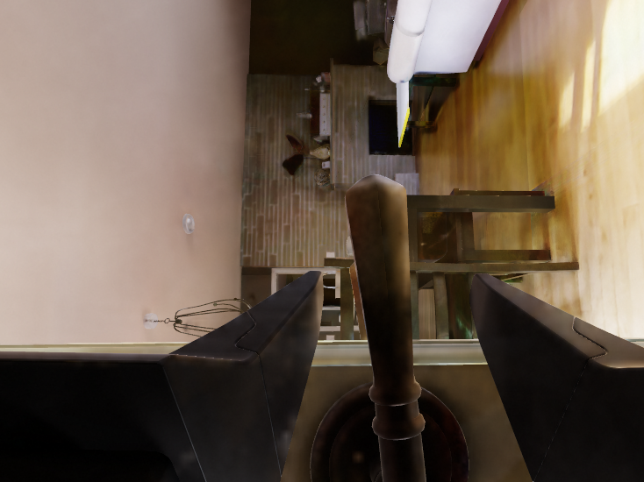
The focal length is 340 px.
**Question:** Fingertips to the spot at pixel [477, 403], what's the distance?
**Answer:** 79 mm

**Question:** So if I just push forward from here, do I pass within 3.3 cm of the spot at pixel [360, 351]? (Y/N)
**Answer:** N

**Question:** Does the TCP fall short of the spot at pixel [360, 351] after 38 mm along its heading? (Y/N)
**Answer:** N

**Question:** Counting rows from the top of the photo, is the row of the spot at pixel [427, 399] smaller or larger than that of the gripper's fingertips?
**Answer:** larger

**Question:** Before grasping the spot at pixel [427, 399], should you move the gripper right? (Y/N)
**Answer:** Y

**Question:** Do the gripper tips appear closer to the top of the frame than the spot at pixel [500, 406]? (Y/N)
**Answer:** Y

